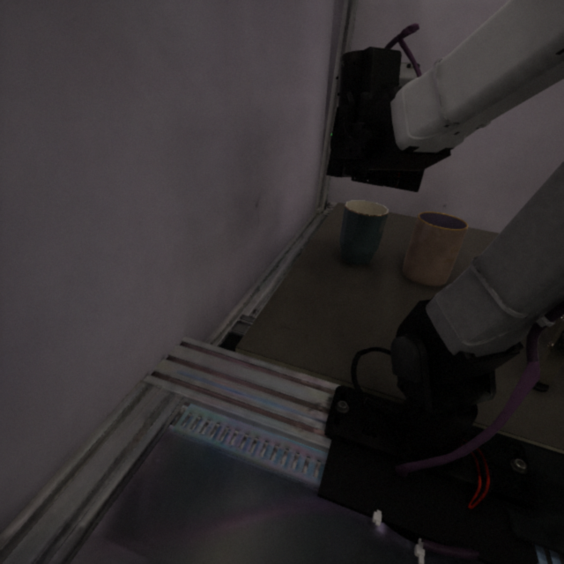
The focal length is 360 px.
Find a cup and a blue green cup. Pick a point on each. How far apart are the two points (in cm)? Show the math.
Cup: pixel (432, 245), depth ~ 62.4 cm
Blue green cup: pixel (366, 231), depth ~ 65.9 cm
Offset in the image plane ~ 11.2 cm
Depth offset = 65.9 - 62.4 = 3.5 cm
Total distance = sqrt(offset in the image plane**2 + depth offset**2) = sqrt(11.2**2 + 3.5**2) = 11.7 cm
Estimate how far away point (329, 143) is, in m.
0.998
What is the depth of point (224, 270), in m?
0.570
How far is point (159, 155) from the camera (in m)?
0.361
